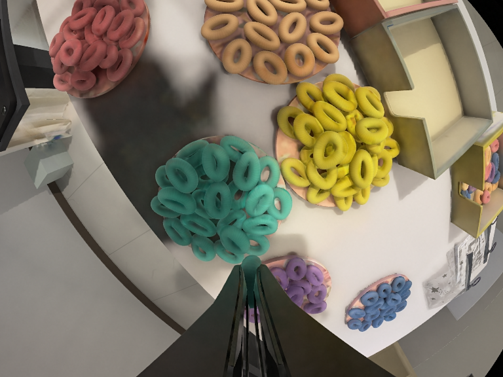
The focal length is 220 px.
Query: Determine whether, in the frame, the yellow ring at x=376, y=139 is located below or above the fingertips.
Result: above
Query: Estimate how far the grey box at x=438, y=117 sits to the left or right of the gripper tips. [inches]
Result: right by 7.2 in
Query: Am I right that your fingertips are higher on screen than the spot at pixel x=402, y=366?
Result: yes
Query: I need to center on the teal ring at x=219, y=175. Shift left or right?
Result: left
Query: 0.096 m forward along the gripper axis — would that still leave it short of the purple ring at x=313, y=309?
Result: no
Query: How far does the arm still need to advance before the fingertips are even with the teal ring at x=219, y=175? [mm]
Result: 63 mm
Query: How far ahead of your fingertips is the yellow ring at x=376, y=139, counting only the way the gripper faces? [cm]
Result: 5.0 cm
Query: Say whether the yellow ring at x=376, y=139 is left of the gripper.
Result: no
